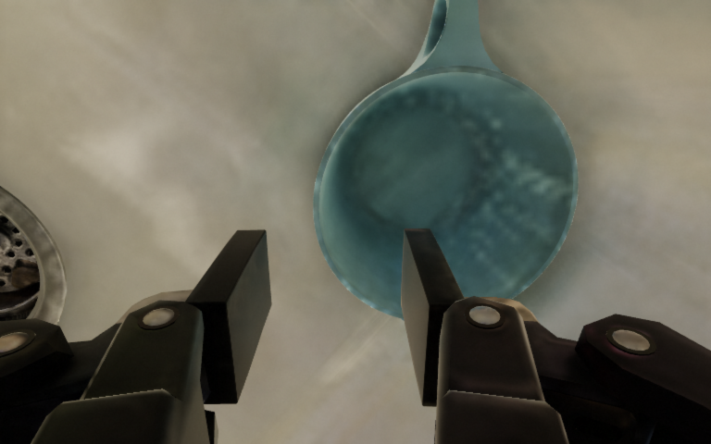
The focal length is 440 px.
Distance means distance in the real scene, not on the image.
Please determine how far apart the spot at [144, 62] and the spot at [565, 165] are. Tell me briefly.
Around 178 mm, point to point.

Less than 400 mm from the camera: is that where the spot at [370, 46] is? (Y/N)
Y

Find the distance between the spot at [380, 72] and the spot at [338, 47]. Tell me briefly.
About 22 mm apart.

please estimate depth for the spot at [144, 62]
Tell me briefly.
Approximately 192 mm.

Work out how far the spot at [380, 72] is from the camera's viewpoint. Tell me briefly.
Around 203 mm.

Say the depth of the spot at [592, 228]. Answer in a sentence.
It's roughly 192 mm from the lens.

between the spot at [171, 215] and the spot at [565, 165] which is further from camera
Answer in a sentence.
That's the spot at [171, 215].

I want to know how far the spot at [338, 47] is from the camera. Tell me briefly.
197 mm, roughly.

